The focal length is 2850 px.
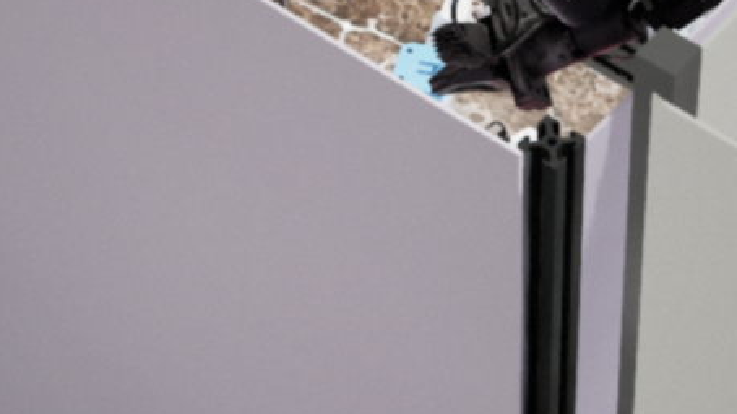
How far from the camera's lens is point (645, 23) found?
2.645 m

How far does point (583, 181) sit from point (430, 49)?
1211 mm

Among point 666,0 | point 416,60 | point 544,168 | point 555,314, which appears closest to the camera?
point 544,168

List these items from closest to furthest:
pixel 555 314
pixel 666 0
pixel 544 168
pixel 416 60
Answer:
pixel 544 168, pixel 555 314, pixel 666 0, pixel 416 60

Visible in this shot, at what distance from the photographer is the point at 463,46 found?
101.73 inches

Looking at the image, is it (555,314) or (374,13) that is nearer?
(555,314)

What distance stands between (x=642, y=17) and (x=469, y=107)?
0.406 metres

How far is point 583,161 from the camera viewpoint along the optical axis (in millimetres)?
1775

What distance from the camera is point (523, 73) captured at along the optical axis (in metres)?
2.629

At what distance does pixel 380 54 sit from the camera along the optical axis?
3050 millimetres

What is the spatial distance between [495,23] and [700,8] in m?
0.191

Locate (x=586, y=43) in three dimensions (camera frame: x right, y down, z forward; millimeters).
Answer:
(200, -150, 2612)

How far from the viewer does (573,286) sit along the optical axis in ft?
6.135

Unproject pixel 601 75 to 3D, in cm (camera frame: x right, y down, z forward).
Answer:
(24.6, -13.9, 302.0)

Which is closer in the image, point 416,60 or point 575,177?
point 575,177

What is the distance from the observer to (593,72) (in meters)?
3.023

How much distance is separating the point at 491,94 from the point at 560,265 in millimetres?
1187

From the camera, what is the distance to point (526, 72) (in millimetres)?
2639

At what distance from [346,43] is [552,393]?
117.3 cm

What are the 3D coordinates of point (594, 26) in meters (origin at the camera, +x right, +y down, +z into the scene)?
(0.206, -0.164, 2.603)

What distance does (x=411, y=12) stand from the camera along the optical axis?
10.125 ft

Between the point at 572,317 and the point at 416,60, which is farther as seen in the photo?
the point at 416,60

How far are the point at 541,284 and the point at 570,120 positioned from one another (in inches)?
45.18
